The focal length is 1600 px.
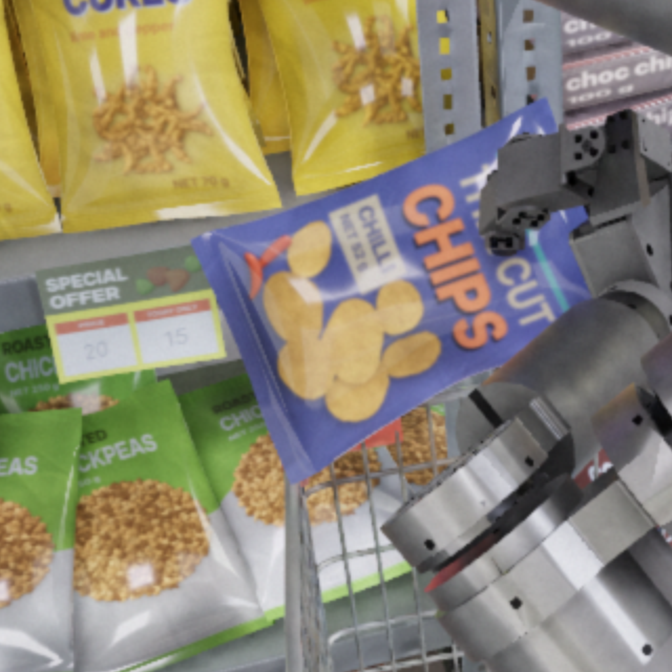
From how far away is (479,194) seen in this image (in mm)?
808

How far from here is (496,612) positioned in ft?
1.73

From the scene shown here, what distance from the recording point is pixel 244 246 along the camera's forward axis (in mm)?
843

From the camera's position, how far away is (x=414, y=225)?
81.4cm

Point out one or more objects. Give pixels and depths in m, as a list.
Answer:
- metal shelf rack (143, 290): 0.995 m
- yellow corn snack packet (139, 143): 0.999 m

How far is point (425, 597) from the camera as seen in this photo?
1.24 meters

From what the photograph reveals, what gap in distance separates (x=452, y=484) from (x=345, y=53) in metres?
0.54

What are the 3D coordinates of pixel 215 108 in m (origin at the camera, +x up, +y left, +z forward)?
(0.142, 0.074, 1.009)

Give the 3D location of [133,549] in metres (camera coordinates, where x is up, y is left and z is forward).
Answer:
(-0.161, 0.152, 1.221)

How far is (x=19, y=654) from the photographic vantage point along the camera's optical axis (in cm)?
117.4

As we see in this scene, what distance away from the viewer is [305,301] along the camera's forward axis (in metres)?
0.83

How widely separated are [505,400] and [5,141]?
0.51 metres

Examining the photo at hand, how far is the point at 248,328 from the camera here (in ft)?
2.79

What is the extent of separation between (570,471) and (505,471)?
57 millimetres
